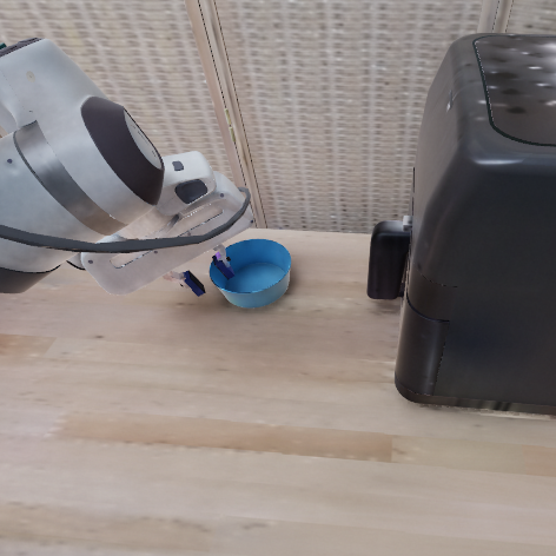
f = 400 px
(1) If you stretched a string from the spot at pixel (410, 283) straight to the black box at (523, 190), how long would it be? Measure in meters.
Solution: 0.132
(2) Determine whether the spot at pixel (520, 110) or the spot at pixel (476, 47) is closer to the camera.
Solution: spot at pixel (520, 110)
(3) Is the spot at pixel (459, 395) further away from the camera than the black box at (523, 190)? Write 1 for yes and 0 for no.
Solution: 1
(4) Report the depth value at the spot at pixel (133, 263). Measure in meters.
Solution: 0.541
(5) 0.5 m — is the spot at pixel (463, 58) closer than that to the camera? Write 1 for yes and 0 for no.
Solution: 1
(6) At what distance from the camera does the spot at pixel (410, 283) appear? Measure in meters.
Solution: 0.342
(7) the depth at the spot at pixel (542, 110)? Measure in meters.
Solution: 0.262
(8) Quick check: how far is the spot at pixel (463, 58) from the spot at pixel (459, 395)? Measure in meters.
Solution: 0.343
